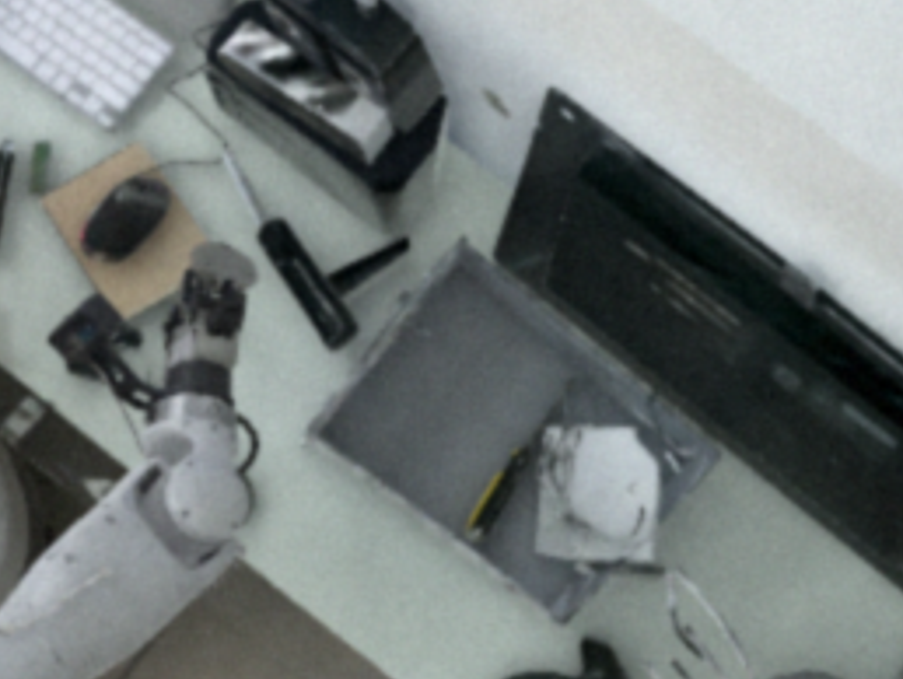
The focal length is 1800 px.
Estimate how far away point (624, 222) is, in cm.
158.0
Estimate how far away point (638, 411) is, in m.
1.79
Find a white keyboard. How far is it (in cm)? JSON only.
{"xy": [68, 26], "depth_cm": 186.3}
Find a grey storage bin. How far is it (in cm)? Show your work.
Location: (446, 400)
Opposite edges: (431, 535), (590, 346)
Size in pixels = √((590 − 431)² + (535 − 346)²) = 247 px
Real size ≈ 23.5 cm
Depth = focal length × real size / size in pixels = 1800 × 23.5 / 247 = 171.3 cm
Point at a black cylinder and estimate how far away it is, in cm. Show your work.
Location: (313, 302)
Opposite edges: (224, 155), (349, 346)
Size in pixels = √((349 − 224)² + (346 − 155)²) = 228 px
Real size ≈ 23.3 cm
Depth = focal length × real size / size in pixels = 1800 × 23.3 / 228 = 183.9 cm
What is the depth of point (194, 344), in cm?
155.3
